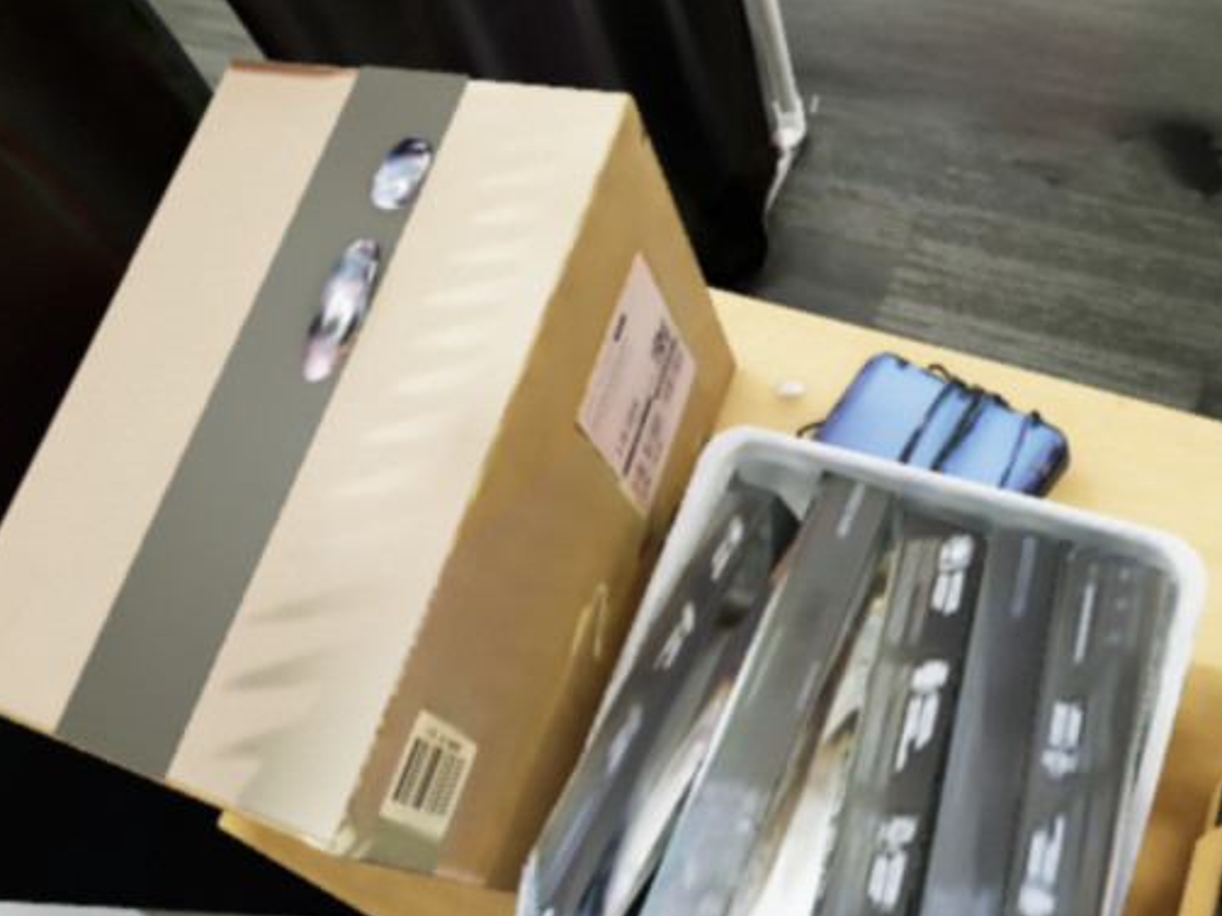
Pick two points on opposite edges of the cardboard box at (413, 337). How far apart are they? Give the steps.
True size ≈ 38.5 cm
Endpoints: (216, 806), (520, 85)
Size in the image = √((520 - 216)² + (806 - 85)²) = 782 px
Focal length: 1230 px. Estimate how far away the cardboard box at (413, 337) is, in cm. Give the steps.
Depth = focal length · true size / size in the image = 1230 · 38.5 / 782 = 60.6 cm
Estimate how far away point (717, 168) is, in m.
1.95
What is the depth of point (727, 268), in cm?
195.5
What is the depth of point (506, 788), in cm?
67.2
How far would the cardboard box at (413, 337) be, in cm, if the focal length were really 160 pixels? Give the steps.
Depth = focal length · true size / size in the image = 160 · 38.5 / 782 = 7.9 cm
